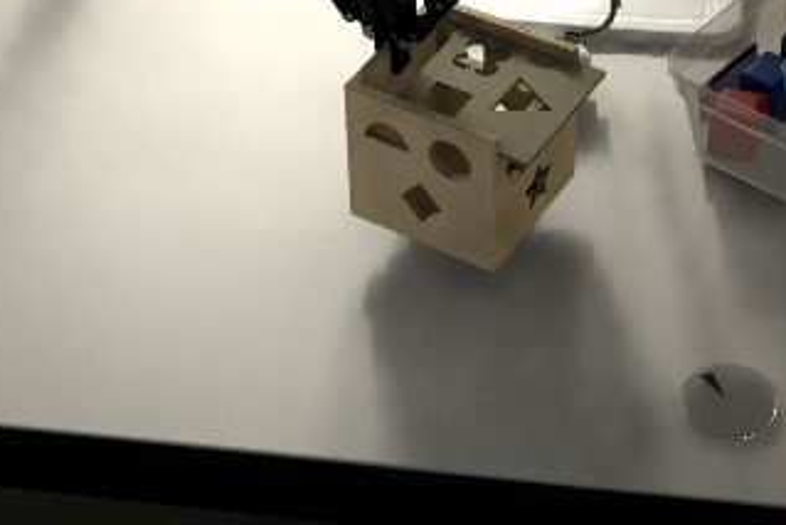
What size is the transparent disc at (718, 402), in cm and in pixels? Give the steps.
Actual size ≈ 7.4 cm
Endpoints: (680, 402), (778, 402)
Size in pixels = 778 - 680 = 98 px
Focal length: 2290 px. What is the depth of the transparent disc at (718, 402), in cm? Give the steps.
Distance from the camera = focal length · actual size / size in pixels = 2290 · 7.4 / 98 = 172.9 cm
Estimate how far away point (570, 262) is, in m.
1.895
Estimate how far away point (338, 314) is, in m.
1.870
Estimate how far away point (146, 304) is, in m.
1.898
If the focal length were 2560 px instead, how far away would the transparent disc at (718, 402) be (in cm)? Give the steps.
Distance from the camera = focal length · actual size / size in pixels = 2560 · 7.4 / 98 = 193.3 cm
